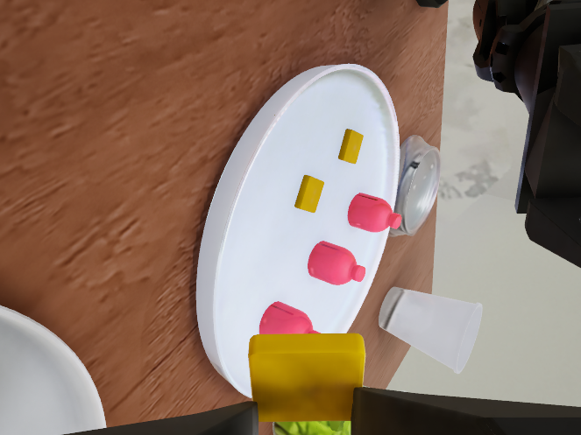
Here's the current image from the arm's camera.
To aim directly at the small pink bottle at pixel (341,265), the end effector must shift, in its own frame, down.
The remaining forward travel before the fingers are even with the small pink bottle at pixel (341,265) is 26.6 centimetres.
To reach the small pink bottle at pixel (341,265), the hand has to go right.
